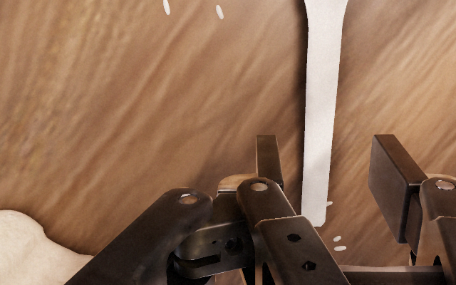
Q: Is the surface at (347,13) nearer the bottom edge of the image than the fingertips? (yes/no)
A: No.
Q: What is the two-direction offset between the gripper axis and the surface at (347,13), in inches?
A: Go 0.5 inches right and 1.8 inches up.
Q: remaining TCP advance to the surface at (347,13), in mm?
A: About 36 millimetres, forward only.
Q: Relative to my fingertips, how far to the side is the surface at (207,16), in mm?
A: It comes to 43 millimetres left.
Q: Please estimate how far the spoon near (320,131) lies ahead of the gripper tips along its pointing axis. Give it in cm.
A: 2.2 centimetres forward.
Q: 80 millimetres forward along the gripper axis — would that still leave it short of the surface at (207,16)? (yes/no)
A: No
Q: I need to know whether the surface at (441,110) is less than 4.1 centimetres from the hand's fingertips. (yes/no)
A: No
